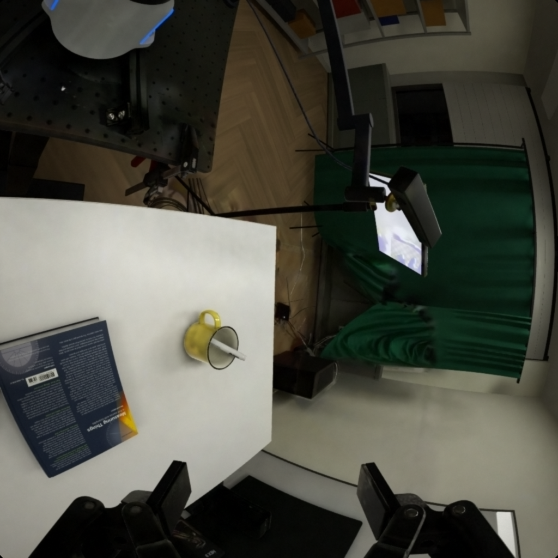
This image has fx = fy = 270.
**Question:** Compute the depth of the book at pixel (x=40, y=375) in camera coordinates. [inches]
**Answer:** 10.5 inches

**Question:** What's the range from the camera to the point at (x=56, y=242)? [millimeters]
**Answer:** 322 millimeters

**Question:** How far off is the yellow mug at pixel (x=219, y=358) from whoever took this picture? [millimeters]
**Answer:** 586 millimeters

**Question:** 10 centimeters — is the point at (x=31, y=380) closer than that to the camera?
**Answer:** No

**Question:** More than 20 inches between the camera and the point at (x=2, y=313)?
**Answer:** No

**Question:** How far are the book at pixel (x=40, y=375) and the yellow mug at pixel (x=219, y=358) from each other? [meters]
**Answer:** 0.385 meters

